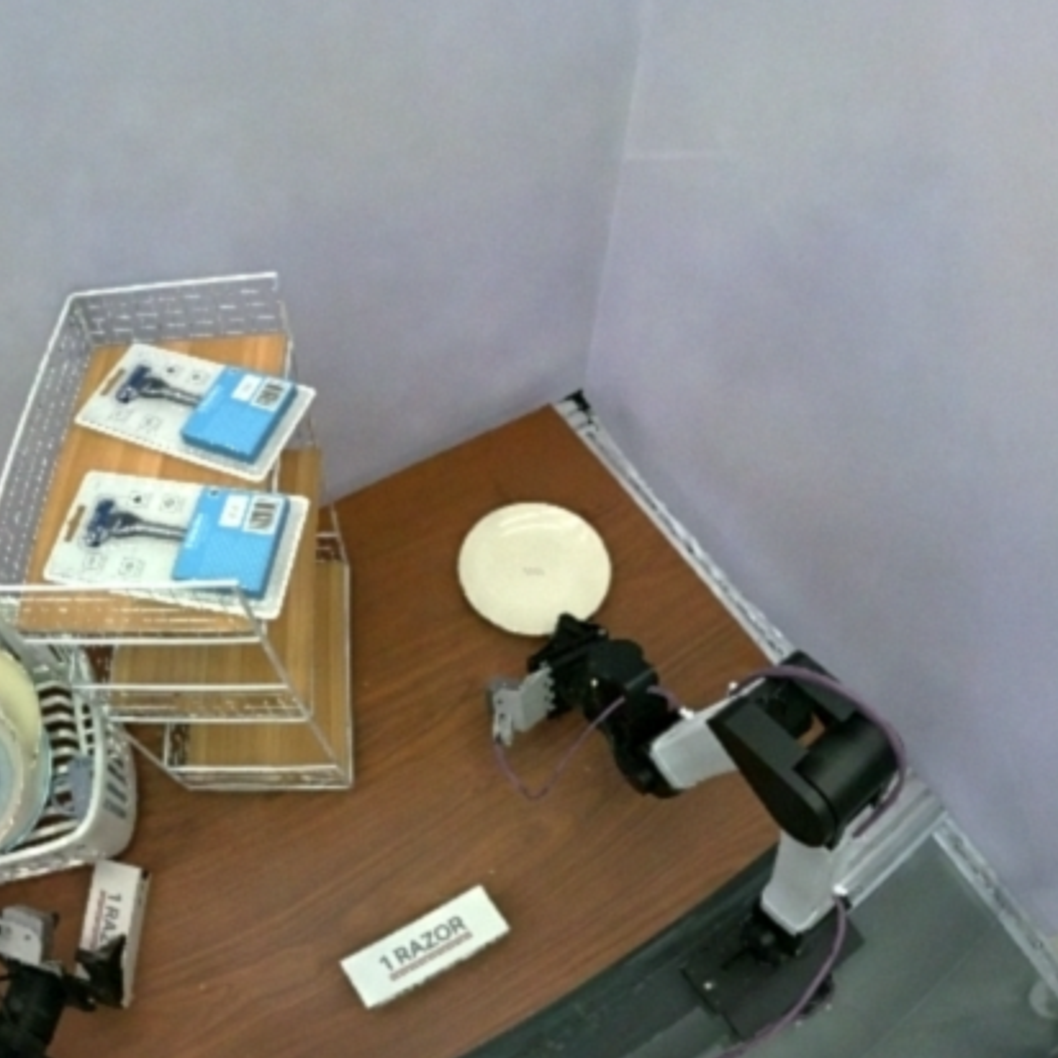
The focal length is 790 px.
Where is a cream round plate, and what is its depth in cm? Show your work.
Pixel: (535, 579)
Endpoints: (459, 568), (611, 568)
Size in the image = 611 − 459 = 152 px
True size ≈ 19.7 cm
Depth = focal length × true size / size in the image = 790 × 19.7 / 152 = 102.4 cm
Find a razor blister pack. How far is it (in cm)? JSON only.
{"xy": [160, 414], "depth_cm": 62.4}
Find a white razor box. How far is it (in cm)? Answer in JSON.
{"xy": [427, 938], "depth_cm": 68.1}
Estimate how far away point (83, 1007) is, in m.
0.54
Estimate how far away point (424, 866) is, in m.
0.79
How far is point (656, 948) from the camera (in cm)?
73.7
